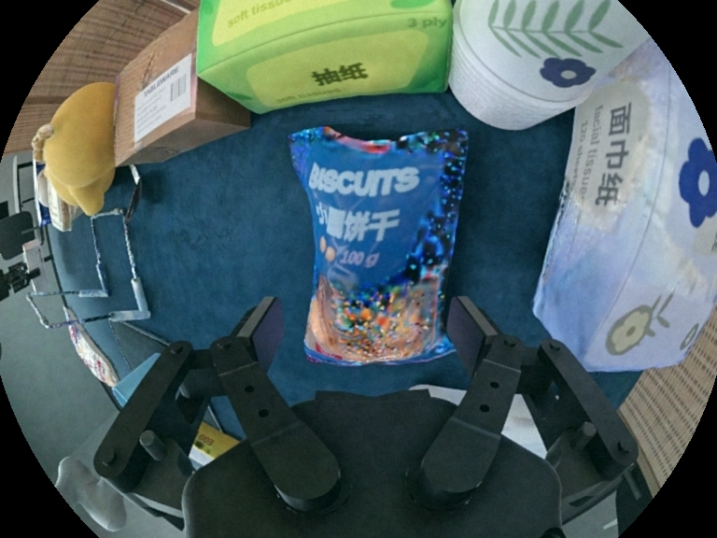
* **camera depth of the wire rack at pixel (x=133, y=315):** 24.4 cm
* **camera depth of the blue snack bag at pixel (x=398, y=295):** 13.9 cm
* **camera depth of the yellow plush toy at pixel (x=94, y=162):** 12.7 cm
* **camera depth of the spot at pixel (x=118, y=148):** 13.2 cm
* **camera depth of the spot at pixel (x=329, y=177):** 13.1 cm
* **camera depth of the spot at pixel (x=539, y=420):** 6.4 cm
